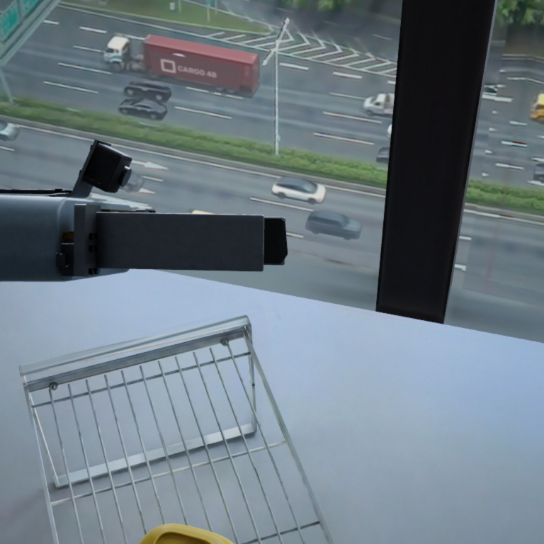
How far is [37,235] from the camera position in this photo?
51.6 cm

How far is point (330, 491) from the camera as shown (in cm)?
99.4

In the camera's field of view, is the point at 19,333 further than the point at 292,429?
Yes

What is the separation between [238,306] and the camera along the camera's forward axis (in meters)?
1.17

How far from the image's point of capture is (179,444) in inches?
40.65

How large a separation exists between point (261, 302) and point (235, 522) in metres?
0.29

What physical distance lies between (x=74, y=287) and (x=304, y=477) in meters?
0.48

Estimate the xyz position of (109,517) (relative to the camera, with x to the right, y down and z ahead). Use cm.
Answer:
(-15.9, 24.0, 97.8)

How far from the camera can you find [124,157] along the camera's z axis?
582 mm

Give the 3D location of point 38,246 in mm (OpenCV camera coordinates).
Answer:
(-120, -13, 516)

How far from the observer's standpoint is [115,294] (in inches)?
46.79

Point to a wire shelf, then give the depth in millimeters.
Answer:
(238, 322), 919 millimeters

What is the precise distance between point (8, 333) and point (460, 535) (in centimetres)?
54.8

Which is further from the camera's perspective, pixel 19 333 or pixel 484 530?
pixel 19 333

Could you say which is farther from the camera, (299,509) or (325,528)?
(299,509)

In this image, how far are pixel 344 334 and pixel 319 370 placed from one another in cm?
5.9

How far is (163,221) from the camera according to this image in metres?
0.53

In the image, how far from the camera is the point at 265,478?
1006 millimetres
